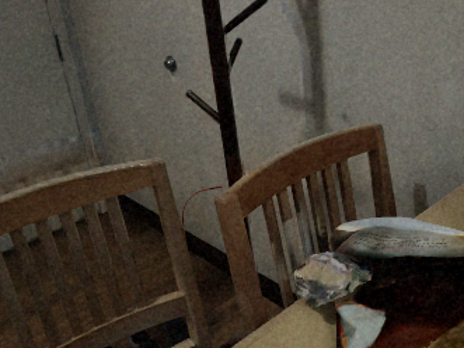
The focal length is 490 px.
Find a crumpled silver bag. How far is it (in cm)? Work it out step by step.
Location: (317, 286)
Endpoints: (323, 252), (340, 297)
Apparent span = sqrt((340 - 323)^2 + (297 - 252)^2) = 48 px
Real span: about 6.7 cm
Depth = focal length * real span / apparent span = 490 * 6.7 / 48 = 68.4 cm
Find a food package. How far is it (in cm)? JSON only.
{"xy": [390, 237], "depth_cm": 60.8}
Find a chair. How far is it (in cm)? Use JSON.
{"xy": [253, 191], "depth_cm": 89.2}
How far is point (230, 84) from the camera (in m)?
1.193
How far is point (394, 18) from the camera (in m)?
1.118
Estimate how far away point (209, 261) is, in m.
2.214
